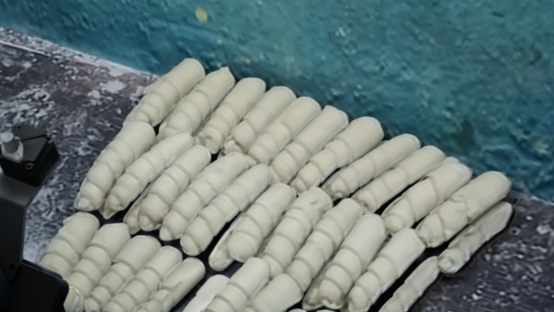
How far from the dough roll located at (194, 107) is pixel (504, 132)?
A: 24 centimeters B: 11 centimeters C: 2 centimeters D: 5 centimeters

A

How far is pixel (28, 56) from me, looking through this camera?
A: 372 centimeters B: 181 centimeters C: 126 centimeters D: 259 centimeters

C

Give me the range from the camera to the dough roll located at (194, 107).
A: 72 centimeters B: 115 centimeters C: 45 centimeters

B

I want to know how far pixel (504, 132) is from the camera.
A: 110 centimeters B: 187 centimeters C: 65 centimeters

A

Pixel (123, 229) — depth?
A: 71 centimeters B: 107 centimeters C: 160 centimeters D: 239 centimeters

B

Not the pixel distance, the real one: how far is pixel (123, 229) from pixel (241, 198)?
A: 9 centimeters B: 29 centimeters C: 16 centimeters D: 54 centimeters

A

